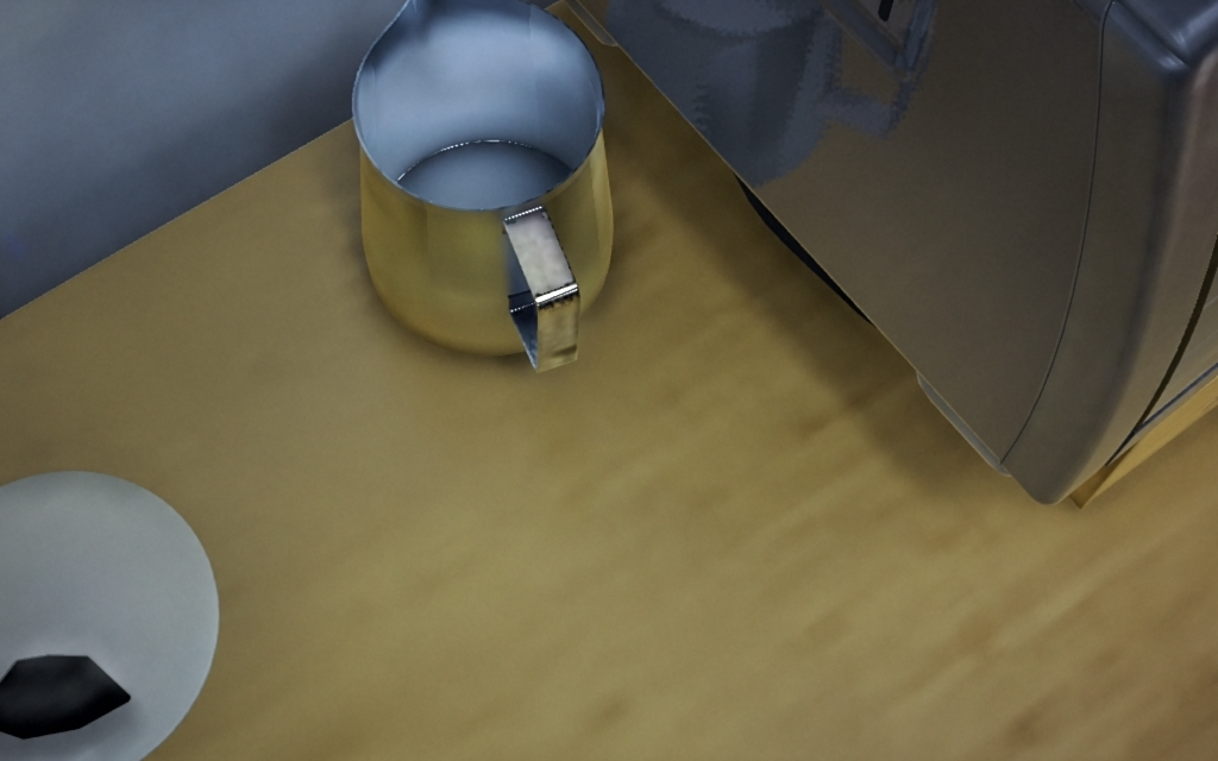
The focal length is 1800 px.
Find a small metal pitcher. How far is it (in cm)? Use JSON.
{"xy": [503, 252], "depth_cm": 48.9}
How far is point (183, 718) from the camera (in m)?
0.499
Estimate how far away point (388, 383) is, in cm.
53.9
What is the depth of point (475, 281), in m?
0.501
